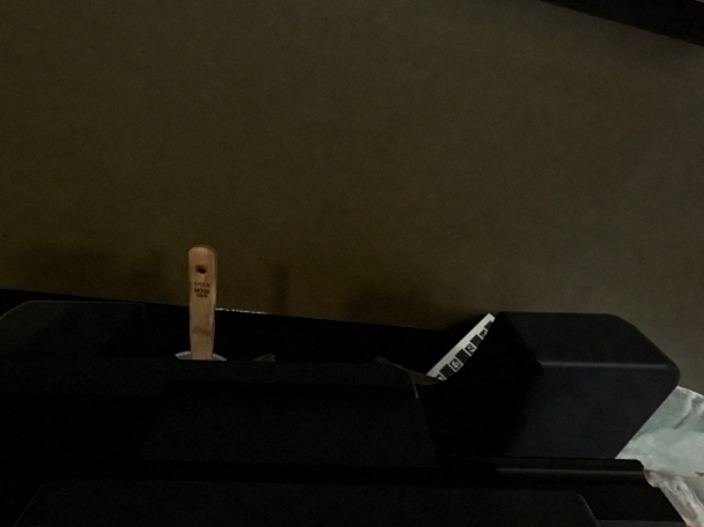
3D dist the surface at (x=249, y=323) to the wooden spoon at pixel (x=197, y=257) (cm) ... 32.2
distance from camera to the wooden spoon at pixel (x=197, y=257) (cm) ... 25.9
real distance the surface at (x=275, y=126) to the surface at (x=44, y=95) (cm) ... 22.6
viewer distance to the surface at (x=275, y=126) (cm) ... 34.4
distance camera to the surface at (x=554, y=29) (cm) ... 30.7
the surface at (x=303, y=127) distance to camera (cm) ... 34.8
